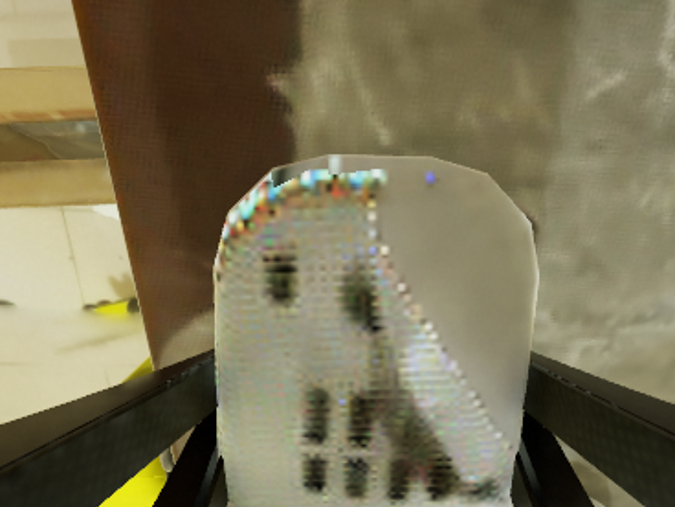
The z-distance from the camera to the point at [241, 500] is 63mm.
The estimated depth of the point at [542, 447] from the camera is 58mm.
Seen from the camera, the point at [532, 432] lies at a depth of 60mm.
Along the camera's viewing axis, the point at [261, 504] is 63mm out.
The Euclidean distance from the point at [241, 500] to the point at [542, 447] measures 58mm.
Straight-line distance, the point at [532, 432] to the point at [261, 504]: 55mm.
